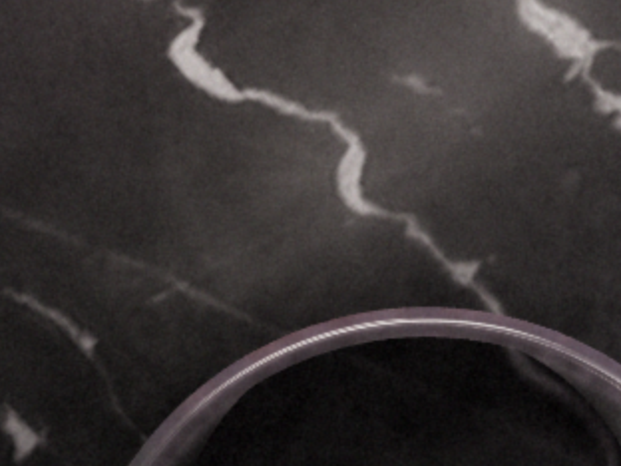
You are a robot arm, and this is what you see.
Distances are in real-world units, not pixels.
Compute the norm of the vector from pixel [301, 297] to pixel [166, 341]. 0.7 inches.
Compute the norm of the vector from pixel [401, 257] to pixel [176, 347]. 1.1 inches.
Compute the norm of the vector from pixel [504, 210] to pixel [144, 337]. 1.8 inches.
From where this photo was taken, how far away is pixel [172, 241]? 5.0 inches.
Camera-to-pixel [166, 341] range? 4.9 inches.
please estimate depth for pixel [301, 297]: 4.9 inches.
